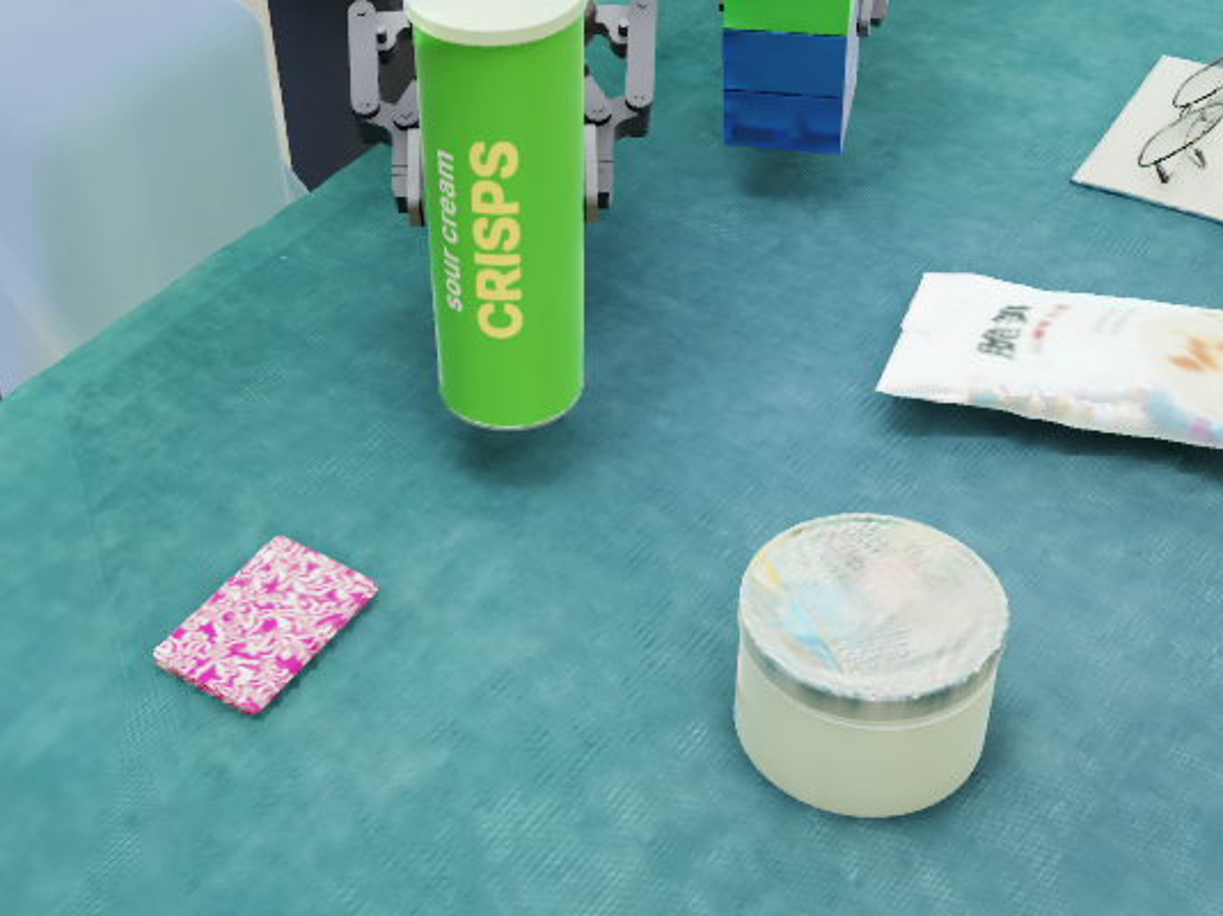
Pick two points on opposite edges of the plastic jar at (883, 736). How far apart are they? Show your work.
True span ~ 9.5 cm
Opposite edges: (735, 717), (982, 750)
Span in the image = sqrt((982 - 735)**2 + (750 - 717)**2) = 249 px
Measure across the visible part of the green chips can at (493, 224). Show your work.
True span ~ 6.5 cm
Opposite edges: (428, 229), (583, 218)
Span in the image = sqrt((583 - 428)**2 + (229 - 218)**2) = 155 px
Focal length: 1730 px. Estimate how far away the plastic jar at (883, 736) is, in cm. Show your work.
Depth = focal length * true span / span in the image = 1730 * 9.5 / 249 = 66.0 cm
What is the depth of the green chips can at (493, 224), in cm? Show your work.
Depth = focal length * true span / span in the image = 1730 * 6.5 / 155 = 72.5 cm
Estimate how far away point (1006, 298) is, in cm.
84.5
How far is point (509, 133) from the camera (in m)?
0.672
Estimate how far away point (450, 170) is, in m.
0.693
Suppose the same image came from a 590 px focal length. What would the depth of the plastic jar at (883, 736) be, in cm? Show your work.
Depth = focal length * true span / span in the image = 590 * 9.5 / 249 = 22.5 cm
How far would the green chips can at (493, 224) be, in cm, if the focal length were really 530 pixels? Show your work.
Depth = focal length * true span / span in the image = 530 * 6.5 / 155 = 22.2 cm
